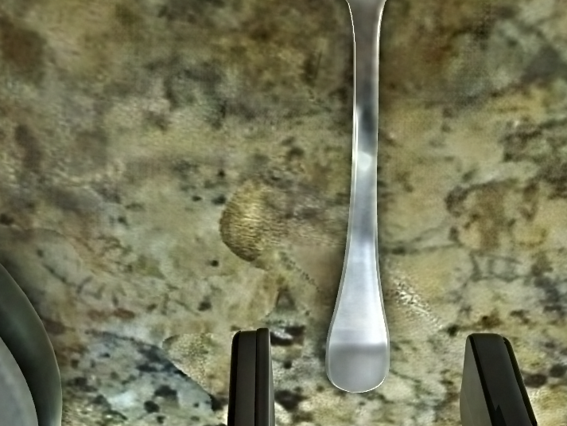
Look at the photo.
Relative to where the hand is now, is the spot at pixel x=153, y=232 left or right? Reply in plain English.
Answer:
Relative to my fingers, the spot at pixel x=153, y=232 is on my left.
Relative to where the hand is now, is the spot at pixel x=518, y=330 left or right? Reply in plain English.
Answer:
Relative to my fingers, the spot at pixel x=518, y=330 is on my right.
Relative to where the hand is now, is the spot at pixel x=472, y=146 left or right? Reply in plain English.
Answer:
Relative to my fingers, the spot at pixel x=472, y=146 is on my right.
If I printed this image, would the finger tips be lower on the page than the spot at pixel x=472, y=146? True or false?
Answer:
True.
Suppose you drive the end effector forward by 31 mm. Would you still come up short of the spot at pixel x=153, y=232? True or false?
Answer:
True
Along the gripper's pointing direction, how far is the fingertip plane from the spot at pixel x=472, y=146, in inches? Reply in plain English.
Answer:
The along-axis distance from the fingertips to the spot at pixel x=472, y=146 works out to 2.9 in.
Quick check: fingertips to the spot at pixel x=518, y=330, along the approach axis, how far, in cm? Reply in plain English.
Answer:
The axial distance from the jaws to the spot at pixel x=518, y=330 is 7.3 cm.
